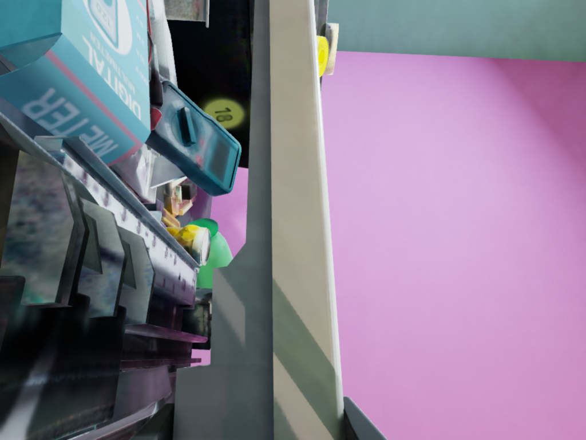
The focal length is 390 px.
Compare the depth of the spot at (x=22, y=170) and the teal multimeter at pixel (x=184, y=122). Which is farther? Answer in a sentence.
The more distant is the teal multimeter at pixel (x=184, y=122).
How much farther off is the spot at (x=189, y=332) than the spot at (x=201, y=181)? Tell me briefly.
Looks like 16.0 centimetres.
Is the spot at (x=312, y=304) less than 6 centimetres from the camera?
No.
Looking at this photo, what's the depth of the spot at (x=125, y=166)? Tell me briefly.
Depth: 40.1 centimetres.
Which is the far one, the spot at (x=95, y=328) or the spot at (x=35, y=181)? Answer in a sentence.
The spot at (x=95, y=328) sits farther back.
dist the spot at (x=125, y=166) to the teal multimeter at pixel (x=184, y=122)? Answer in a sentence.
They're about 7.8 centimetres apart.
